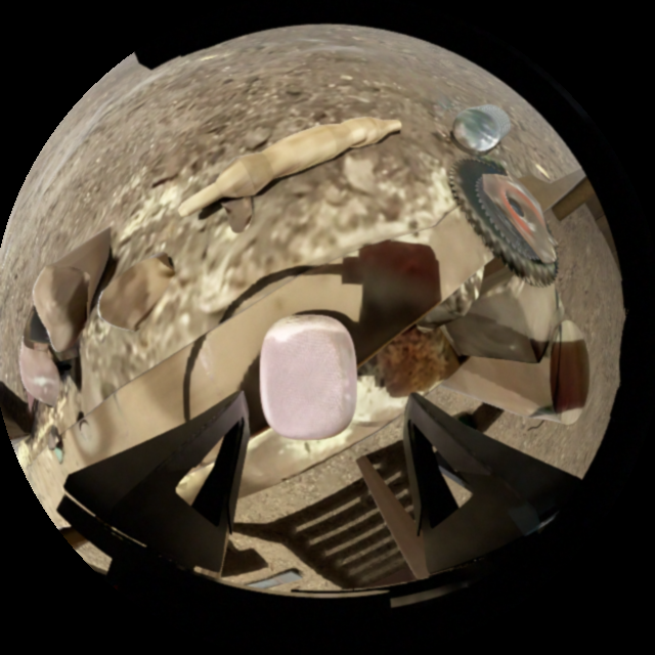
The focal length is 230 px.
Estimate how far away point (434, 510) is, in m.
0.063
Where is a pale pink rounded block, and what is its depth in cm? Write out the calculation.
Location: (315, 351)
Edges: (308, 315), (308, 439)
Size in pixels = 439 - 315 = 124 px
Physical size ≈ 6.1 cm
Depth = focal length * physical size / size in pixels = 230 * 6.1 / 124 = 11.3 cm
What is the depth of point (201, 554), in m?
0.041
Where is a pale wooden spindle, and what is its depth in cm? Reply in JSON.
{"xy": [298, 145], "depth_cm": 15.4}
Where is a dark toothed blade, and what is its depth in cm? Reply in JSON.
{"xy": [486, 228], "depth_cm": 16.9}
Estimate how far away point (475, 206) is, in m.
0.175
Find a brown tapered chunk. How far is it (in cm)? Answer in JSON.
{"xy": [67, 302], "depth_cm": 10.7}
